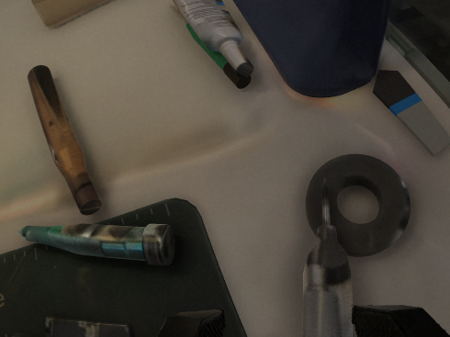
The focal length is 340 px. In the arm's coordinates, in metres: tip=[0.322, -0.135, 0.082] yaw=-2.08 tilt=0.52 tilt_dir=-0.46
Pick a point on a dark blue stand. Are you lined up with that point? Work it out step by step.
Dark blue stand: at (338, 25)
Where the gripper would land: (281, 320)
Gap right in the picture ≈ 0.044 m
Gap up in the picture ≈ 0.178 m
Picture right, in the arm's axes = (cos(yaw), sin(yaw)) = (cos(-2.08), sin(-2.08)) = (-0.487, -0.873)
Picture up, in the arm's axes = (-sin(yaw), cos(yaw)) = (0.873, -0.487)
Move = gap right × picture right + gap up × picture up = 0.044 × (-0.487, -0.873) + 0.178 × (0.873, -0.487) = (0.134, -0.125) m
New position = tip + move = (0.322, -0.135) + (0.134, -0.125) = (0.456, -0.260) m
Distance to move = √(0.134² + (-0.125)²) = 0.183 m
Lined up (within 0.02 m)? 0.183 ≥ 0.02, so no
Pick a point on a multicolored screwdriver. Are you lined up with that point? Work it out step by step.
Multicolored screwdriver: at (154, 249)
Where the gripper would land: (281, 320)
Gap right in the picture ≈ -0.050 m
Gap up in the picture ≈ 0.027 m
Picture right, in the arm's axes = (cos(yaw), sin(yaw)) = (cos(-2.08), sin(-2.08)) = (-0.487, -0.873)
Picture up, in the arm's axes = (-sin(yaw), cos(yaw)) = (0.873, -0.487)
Move = gap right × picture right + gap up × picture up = -0.050 × (-0.487, -0.873) + 0.027 × (0.873, -0.487) = (0.048, 0.031) m
New position = tip + move = (0.322, -0.135) + (0.048, 0.031) = (0.370, -0.104) m
Distance to move = √(0.048² + 0.031²) = 0.057 m
Lined up (within 0.02 m)? 0.057 ≥ 0.02, so no
